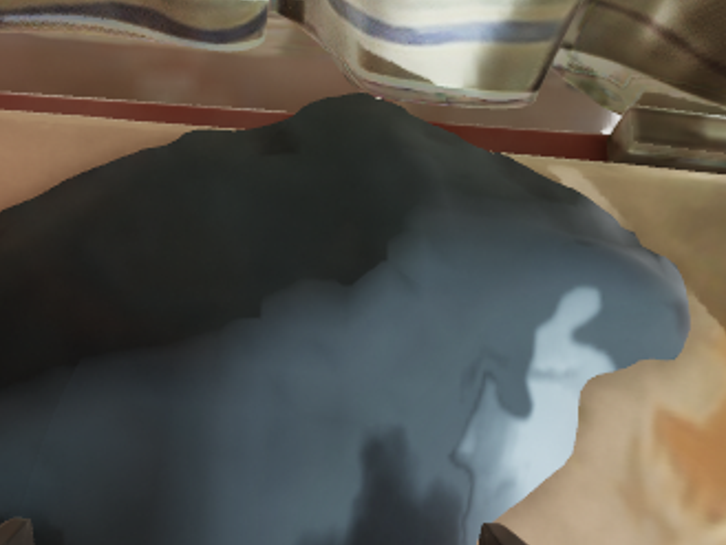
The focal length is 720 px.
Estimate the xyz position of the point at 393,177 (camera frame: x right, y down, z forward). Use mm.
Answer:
(12, -38, 284)

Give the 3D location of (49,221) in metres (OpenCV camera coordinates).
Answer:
(-0.129, -0.021, 0.281)

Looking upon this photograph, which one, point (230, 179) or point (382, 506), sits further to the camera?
point (230, 179)

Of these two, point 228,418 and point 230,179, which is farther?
point 230,179

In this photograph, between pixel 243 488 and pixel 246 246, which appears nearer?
pixel 243 488

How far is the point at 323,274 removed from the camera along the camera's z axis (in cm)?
23.9

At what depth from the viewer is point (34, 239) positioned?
0.271m

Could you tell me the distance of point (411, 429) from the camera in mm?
239

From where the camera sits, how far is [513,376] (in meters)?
0.264

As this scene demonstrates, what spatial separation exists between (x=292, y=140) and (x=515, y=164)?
0.111 metres

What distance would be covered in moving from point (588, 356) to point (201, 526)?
0.173m

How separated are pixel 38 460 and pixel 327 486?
0.299ft

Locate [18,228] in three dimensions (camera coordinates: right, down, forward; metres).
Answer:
(-0.147, -0.019, 0.290)

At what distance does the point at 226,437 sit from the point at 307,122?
0.593ft

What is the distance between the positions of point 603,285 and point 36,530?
8.68 inches

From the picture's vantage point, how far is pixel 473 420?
255mm

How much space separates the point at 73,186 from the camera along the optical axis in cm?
31.5

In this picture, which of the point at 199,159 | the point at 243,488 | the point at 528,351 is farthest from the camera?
the point at 199,159

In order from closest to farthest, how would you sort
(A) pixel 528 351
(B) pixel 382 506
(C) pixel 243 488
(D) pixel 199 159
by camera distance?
1. (C) pixel 243 488
2. (B) pixel 382 506
3. (A) pixel 528 351
4. (D) pixel 199 159

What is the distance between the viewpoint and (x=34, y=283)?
248 millimetres

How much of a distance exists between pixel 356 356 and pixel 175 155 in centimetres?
14.4

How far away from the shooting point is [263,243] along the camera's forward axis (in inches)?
9.86

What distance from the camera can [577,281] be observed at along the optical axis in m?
0.285
